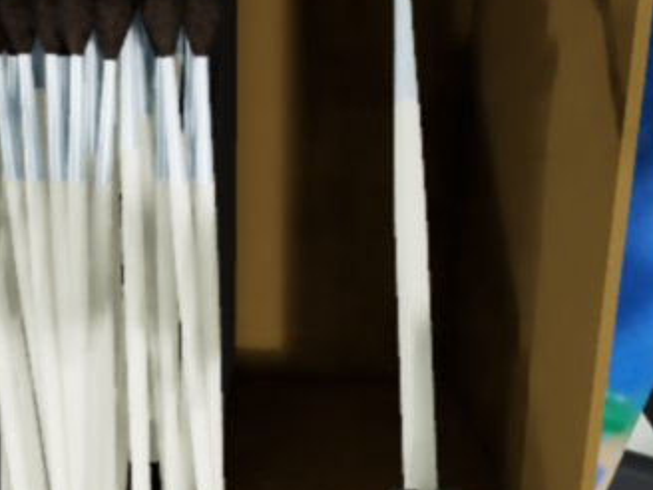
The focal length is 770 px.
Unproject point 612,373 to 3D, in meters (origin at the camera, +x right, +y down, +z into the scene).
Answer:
(0.170, 0.078, 0.474)

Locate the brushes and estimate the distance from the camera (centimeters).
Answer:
[58,4], 22.8 centimeters

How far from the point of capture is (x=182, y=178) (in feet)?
0.784

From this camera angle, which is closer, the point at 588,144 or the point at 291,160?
the point at 588,144

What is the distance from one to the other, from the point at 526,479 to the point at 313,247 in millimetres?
188

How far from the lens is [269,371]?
1.509 feet

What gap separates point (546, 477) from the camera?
28.4 centimetres

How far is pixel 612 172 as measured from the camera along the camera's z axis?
235 mm

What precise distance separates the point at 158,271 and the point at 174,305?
0.042ft

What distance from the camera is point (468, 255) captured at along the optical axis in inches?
16.43

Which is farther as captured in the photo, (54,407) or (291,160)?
(291,160)

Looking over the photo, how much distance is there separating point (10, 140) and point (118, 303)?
2.66 inches

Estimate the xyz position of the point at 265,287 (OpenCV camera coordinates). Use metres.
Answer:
(-0.036, 0.026, 0.450)

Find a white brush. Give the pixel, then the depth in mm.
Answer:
(407, 184), 188 mm

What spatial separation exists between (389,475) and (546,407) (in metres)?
0.091

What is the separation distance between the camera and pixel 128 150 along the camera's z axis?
0.243 m

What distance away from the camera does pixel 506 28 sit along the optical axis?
356 mm

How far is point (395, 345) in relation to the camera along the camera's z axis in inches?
18.11
